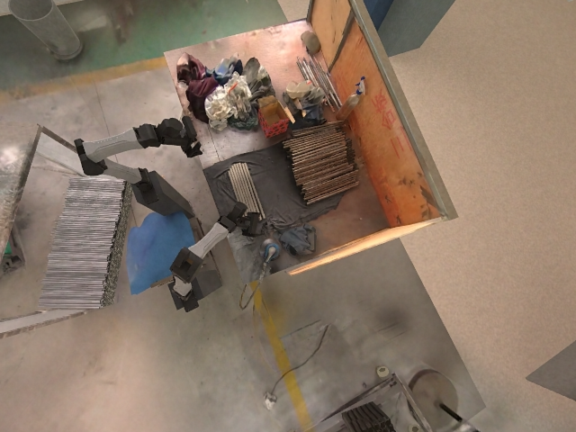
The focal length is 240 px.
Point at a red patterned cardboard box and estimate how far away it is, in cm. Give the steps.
Location: (272, 107)
Edges: (266, 97), (281, 132)
Size in the image = √((281 − 266)² + (132 − 97)²) = 38 px
True size ≈ 21.1 cm
Depth = focal length × true size / size in the image = 240 × 21.1 / 38 = 133.3 cm
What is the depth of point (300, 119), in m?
1.480
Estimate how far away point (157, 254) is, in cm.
160.4
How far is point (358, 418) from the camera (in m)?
1.646
